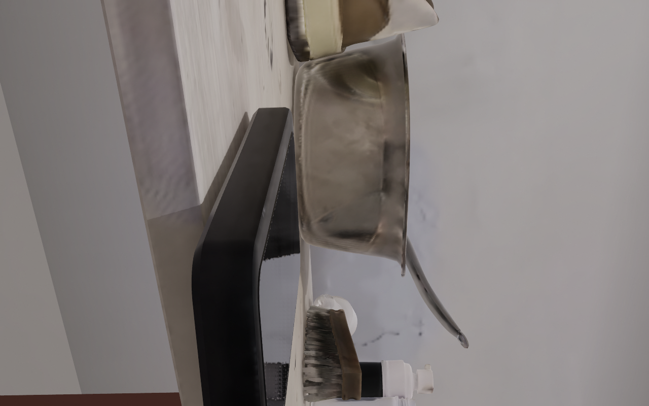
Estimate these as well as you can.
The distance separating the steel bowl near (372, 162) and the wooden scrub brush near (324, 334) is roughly 194 mm.
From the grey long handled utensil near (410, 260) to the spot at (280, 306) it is 406 mm.
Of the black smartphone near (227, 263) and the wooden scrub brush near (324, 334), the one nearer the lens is the black smartphone.
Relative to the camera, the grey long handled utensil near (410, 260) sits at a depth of 650 mm.
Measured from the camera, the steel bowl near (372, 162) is 599 mm away.
